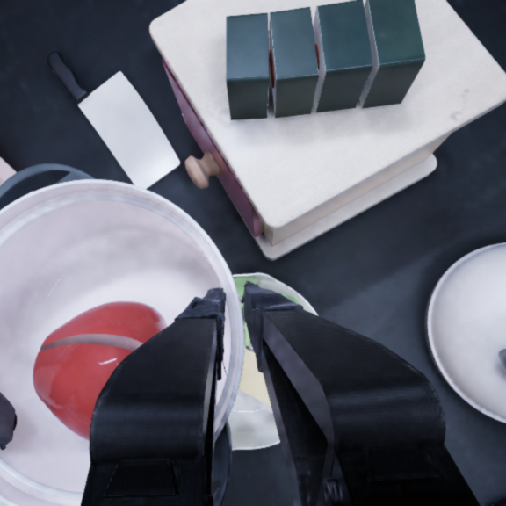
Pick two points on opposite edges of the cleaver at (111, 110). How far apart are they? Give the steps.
Physical span ≈ 4.9 cm
Opposite edges: (92, 125), (137, 92)
Span in pixels = √((137 − 92)² + (125 − 92)²) = 56 px
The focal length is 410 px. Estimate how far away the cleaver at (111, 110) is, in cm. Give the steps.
Distance = focal length × physical span ÷ span in pixels = 410 × 4.9 ÷ 56 = 35.9 cm
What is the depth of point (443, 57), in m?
0.221
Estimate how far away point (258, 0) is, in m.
0.241
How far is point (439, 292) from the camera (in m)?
0.285
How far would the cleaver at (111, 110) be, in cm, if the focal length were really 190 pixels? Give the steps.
Distance = focal length × physical span ÷ span in pixels = 190 × 4.9 ÷ 56 = 16.6 cm
